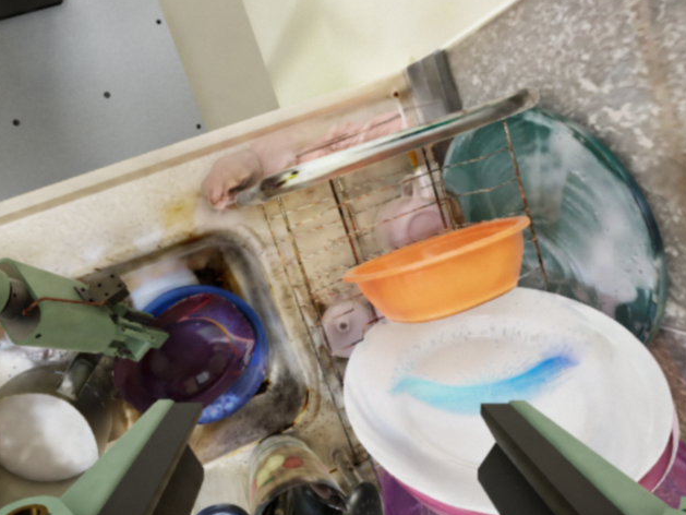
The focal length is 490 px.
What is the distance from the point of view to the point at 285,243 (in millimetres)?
647

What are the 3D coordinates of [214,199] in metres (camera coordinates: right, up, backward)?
(-0.155, 0.070, -0.574)

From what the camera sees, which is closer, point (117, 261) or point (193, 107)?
point (117, 261)

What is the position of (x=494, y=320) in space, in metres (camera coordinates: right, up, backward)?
(0.146, -0.061, -0.487)

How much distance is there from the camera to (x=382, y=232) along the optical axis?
2.028 ft

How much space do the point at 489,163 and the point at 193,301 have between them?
40.9cm

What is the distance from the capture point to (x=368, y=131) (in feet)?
2.048

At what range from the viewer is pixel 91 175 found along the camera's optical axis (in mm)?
564

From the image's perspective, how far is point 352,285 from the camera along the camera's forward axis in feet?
2.230

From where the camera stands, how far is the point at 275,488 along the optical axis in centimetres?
51.2

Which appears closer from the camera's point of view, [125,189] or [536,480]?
[536,480]

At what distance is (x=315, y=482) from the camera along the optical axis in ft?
1.682

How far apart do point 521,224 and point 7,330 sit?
452 millimetres

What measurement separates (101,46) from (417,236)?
822 mm

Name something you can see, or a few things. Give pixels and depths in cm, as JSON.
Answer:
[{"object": "orange container", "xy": [418, 279], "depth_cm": 36.8}, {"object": "printed utensil cup", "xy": [291, 455], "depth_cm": 57.9}, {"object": "metal dish rack", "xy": [264, 189], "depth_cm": 38.1}]

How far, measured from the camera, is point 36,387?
1.819 ft

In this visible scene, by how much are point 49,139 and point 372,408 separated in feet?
3.024
